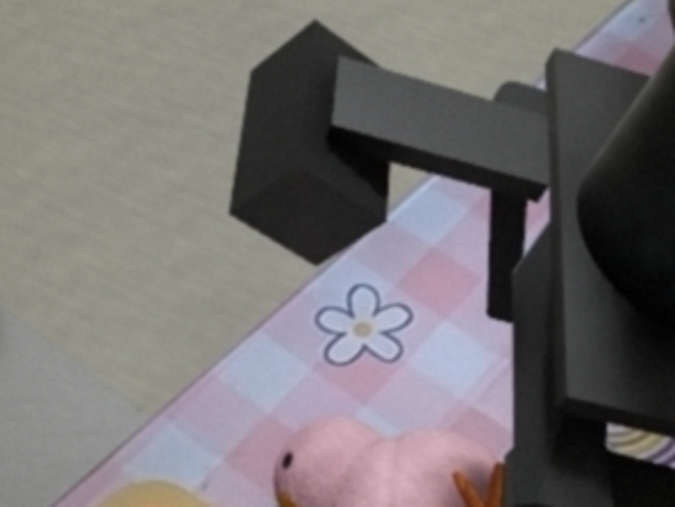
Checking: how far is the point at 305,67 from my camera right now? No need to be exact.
It's about 0.29m away.
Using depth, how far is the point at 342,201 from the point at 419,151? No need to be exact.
Just about 0.02m.
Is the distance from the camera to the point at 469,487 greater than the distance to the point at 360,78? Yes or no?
Yes
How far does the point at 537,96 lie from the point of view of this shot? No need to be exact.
The camera is 0.37m from the point at 537,96.
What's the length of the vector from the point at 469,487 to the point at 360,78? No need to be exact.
My estimate is 0.17m.
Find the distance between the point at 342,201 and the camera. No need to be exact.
I'd estimate 0.28m.
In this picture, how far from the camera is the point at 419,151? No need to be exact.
0.29m or so.
